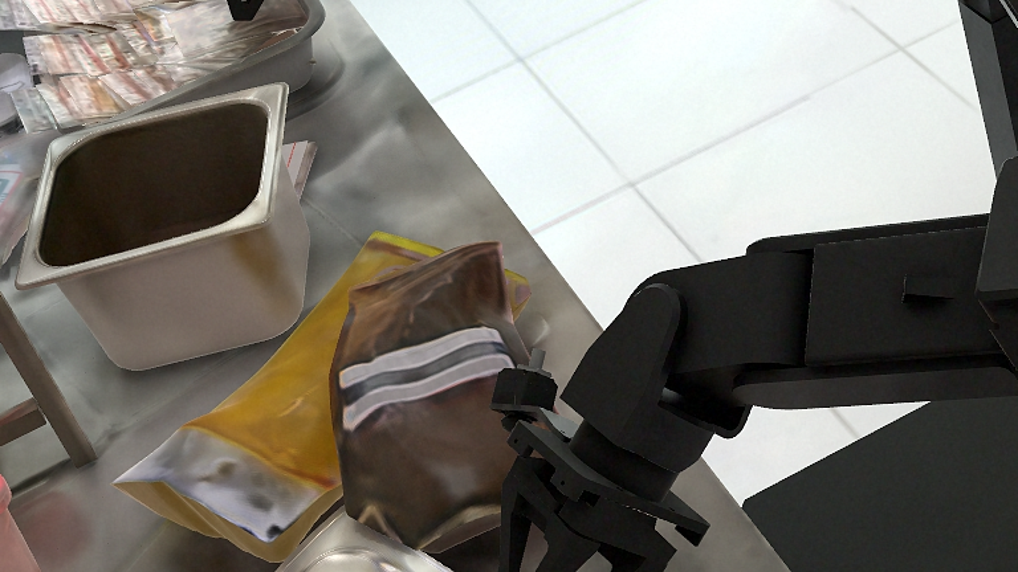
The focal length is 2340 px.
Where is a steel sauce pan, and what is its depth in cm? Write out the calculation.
Location: (192, 199)
Endpoints: (17, 269), (300, 205)
Size in pixels = sqrt((300 - 17)^2 + (269 - 205)^2) = 290 px
True size: about 19.1 cm
Depth = focal length * true size / size in pixels = 2340 * 19.1 / 290 = 154.1 cm
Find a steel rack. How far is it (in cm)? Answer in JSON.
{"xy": [15, 335], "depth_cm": 141.6}
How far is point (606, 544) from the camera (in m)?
1.22
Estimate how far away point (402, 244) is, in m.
1.51
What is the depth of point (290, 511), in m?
1.32
